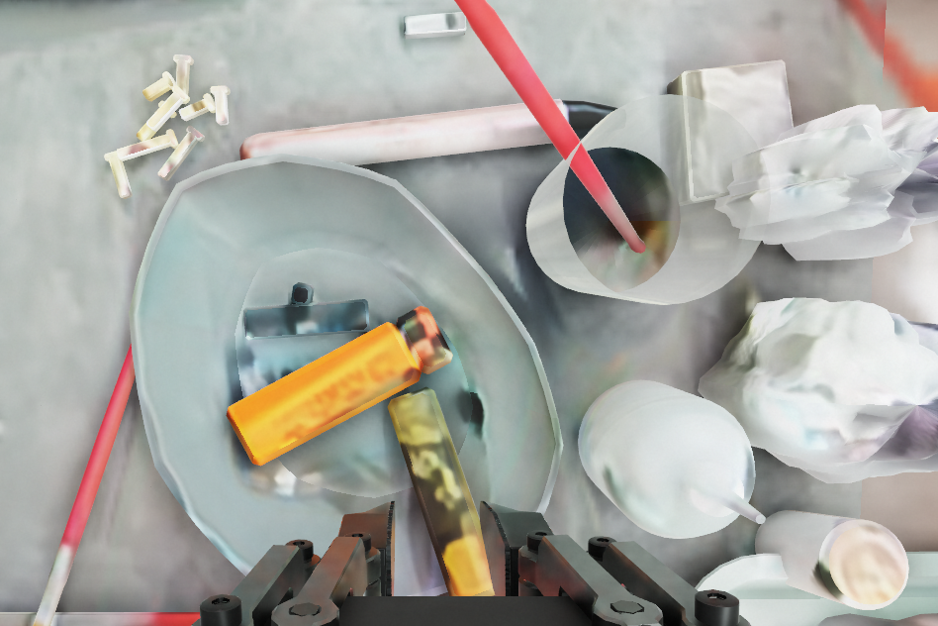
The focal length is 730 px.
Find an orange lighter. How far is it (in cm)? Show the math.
Pixel: (329, 394)
Opposite edges: (239, 438), (440, 331)
Size in the image = sqrt((440 - 239)**2 + (438 - 331)**2) = 228 px
Actual size ~ 8.1 cm
Distance from the camera = focal length * actual size / size in the image = 730 * 8.1 / 228 = 25.9 cm
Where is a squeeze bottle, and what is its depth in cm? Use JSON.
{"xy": [671, 441], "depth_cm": 22.1}
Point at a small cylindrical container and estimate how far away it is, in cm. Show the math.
Pixel: (810, 551)
Opposite edges: (758, 529), (907, 579)
Size in the image = sqrt((907 - 758)**2 + (579 - 529)**2) = 157 px
Actual size ~ 5.2 cm
Distance from the camera = focal length * actual size / size in the image = 730 * 5.2 / 157 = 24.2 cm
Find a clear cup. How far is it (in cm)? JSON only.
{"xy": [606, 208], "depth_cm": 23.3}
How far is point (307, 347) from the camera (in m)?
0.274
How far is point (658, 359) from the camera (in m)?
0.278
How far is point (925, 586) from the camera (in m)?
0.279
